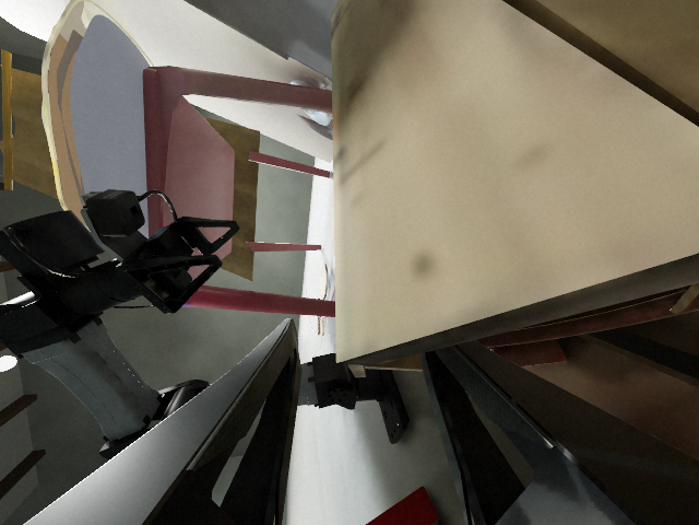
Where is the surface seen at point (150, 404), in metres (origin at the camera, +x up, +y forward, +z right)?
(-0.234, 0.380, -0.330)

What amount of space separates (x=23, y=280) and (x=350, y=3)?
0.43m

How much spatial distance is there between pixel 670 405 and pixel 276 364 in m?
0.15

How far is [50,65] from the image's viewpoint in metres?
0.30

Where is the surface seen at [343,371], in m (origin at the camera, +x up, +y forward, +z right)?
(-0.206, 0.435, -0.011)

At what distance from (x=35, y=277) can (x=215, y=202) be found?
0.57m

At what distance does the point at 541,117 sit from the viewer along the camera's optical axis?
0.094 feet

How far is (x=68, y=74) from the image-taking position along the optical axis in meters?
0.32

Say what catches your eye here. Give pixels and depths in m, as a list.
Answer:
- red chair [178,143]: 0.504 m

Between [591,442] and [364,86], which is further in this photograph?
[364,86]

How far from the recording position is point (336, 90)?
3.63 inches

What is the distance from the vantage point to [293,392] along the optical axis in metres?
0.08

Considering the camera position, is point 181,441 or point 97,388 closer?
point 181,441

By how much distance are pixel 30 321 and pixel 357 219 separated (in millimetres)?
438

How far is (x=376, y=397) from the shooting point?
45.5 cm

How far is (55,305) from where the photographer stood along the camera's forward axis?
0.28 metres

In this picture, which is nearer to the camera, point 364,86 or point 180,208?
point 364,86

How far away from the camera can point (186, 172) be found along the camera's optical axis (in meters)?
0.55
